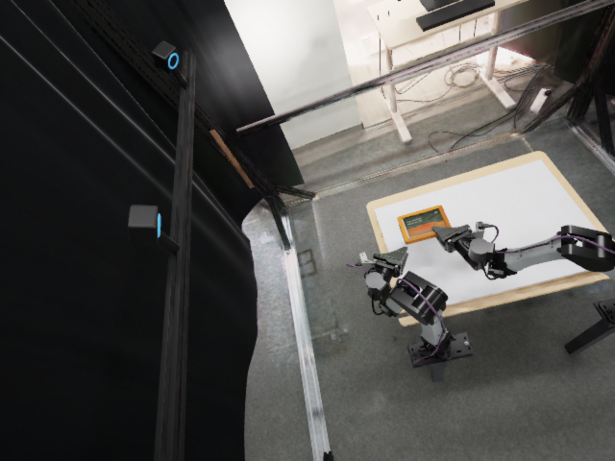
Is the spot at pixel x=545, y=84 set back farther from the camera than the spot at pixel x=262, y=123? Answer yes or no.
Yes.
Is the spot at pixel x=87, y=206 set back farther from the camera than the spot at pixel x=374, y=411? Answer yes or no.
No.
Is the spot at pixel x=282, y=399 set back farther from the camera than the spot at pixel x=509, y=223? Answer yes or no.
Yes.
Determine the distance from the spot at pixel x=467, y=425 to the spot at pixel x=509, y=223. In m, please.
0.93
What's the distance between the spot at pixel x=545, y=84 and the spot at pixel x=282, y=399 in m?
2.74
